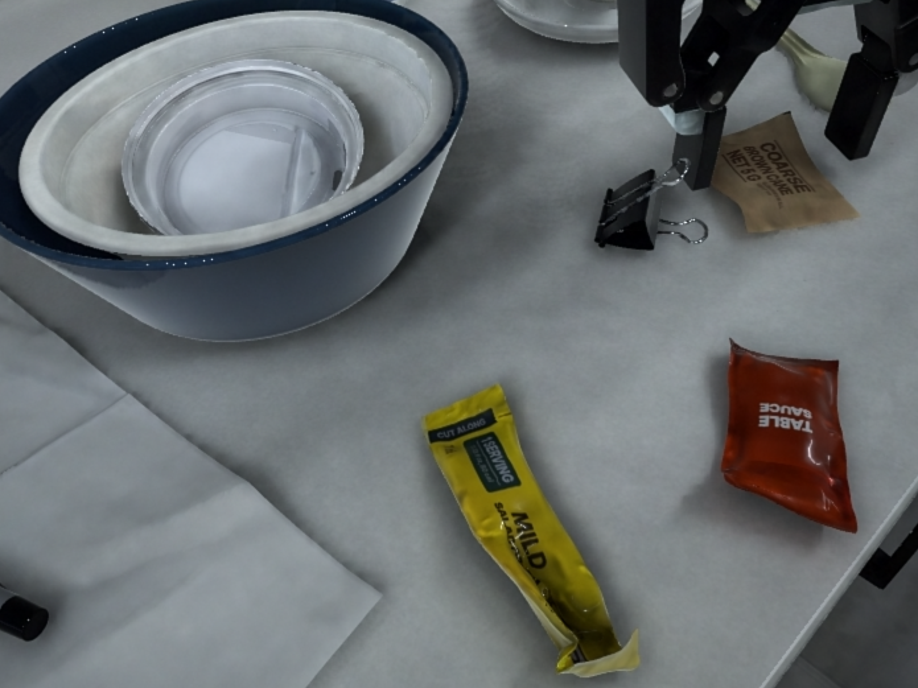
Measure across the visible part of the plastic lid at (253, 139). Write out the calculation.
Actual size ≈ 9.3 cm
Endpoints: (121, 173), (357, 114)
Size in the image = sqrt((357 - 121)^2 + (173 - 114)^2) = 243 px
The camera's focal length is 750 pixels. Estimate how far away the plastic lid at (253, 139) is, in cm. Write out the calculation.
Distance from the camera = focal length * actual size / size in the image = 750 * 9.3 / 243 = 28.7 cm
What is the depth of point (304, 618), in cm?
20.3
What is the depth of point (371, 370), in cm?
26.4
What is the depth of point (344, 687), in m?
0.193
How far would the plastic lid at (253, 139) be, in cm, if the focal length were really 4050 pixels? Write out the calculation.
Distance from the camera = focal length * actual size / size in the image = 4050 * 9.3 / 243 = 155.0 cm
